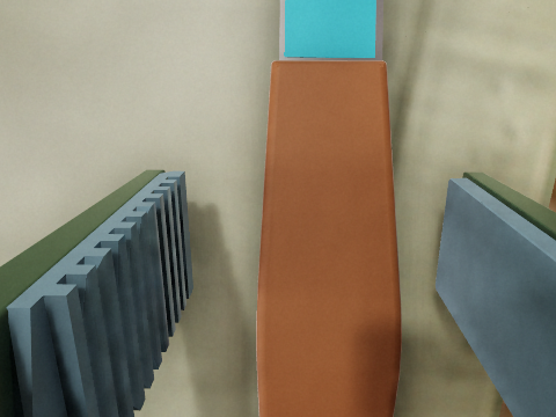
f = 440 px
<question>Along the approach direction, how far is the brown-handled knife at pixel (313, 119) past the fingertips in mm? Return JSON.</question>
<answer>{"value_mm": 9}</answer>
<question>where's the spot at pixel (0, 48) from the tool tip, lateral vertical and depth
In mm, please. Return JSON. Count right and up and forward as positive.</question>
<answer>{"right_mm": -67, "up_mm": 33, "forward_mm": 23}</answer>
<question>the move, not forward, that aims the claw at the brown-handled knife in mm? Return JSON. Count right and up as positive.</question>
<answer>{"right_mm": 0, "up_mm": 20}</answer>
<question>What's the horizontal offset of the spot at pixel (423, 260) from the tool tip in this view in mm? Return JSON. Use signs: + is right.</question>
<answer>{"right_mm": 24}</answer>
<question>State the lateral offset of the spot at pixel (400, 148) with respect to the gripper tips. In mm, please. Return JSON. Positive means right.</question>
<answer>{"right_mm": 19}</answer>
